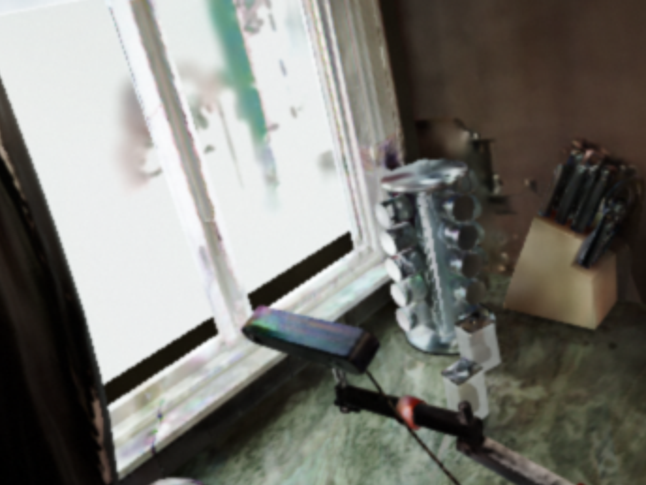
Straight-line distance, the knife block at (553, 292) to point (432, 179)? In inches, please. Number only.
13.0
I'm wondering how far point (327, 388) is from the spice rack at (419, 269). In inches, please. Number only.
11.2
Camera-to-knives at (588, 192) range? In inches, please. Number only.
38.1
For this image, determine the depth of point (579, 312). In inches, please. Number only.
41.9
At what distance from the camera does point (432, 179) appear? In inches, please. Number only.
39.1
